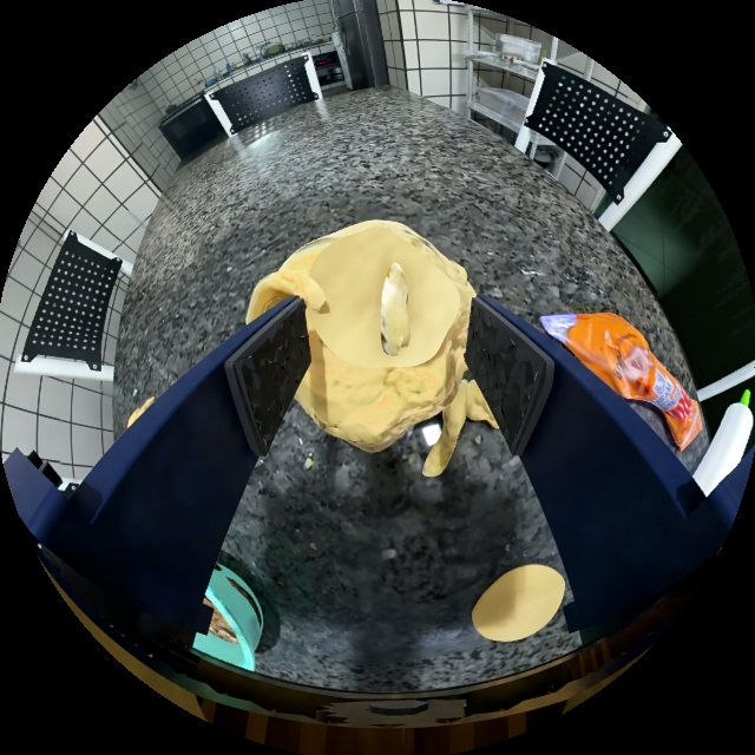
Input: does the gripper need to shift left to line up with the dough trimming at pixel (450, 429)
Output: nope
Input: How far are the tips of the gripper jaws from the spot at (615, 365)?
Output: The gap is 18.3cm.
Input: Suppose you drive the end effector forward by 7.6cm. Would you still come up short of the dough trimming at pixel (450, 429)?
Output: nope
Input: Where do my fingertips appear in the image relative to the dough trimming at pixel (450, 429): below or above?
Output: The fingertips appear above the dough trimming at pixel (450, 429) in the image.
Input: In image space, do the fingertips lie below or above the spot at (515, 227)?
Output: The fingertips appear below the spot at (515, 227) in the image.
